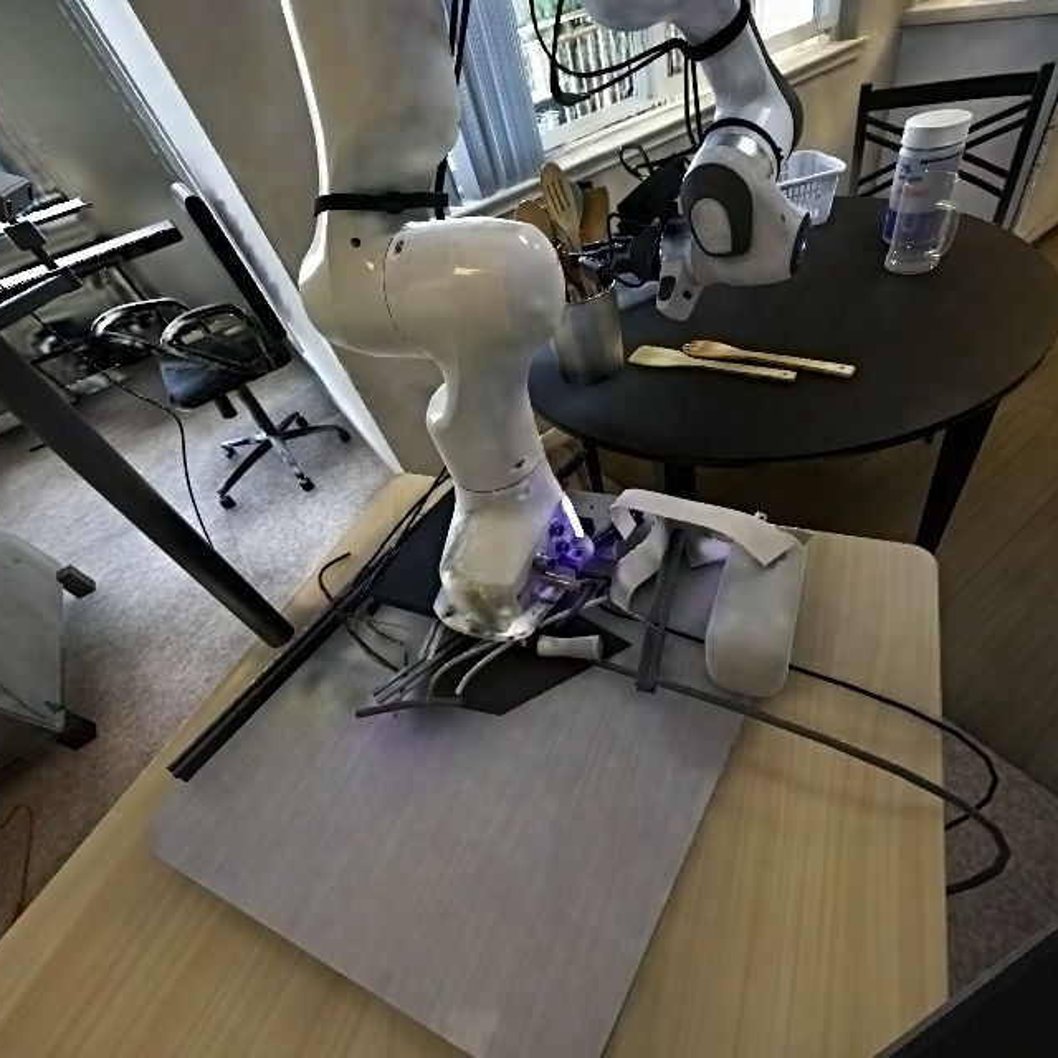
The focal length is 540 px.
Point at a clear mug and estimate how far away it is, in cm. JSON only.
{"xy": [924, 212], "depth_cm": 96.2}
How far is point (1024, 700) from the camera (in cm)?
118.9
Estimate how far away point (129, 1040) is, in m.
0.472
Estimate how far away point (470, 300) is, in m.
0.408
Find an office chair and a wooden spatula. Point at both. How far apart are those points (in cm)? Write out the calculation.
Office chair: at (252, 346), depth ≈ 199.0 cm
Wooden spatula: at (660, 354), depth ≈ 100.1 cm
Offset across the image ≈ 142.4 cm
Depth offset = 199.0 - 100.1 = 98.9 cm
Straight-line distance = √(offset across the image² + depth offset²) = √(142.4² + 98.9²) = 173.4 cm
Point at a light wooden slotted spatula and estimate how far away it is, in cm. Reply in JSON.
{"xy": [561, 190], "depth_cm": 78.7}
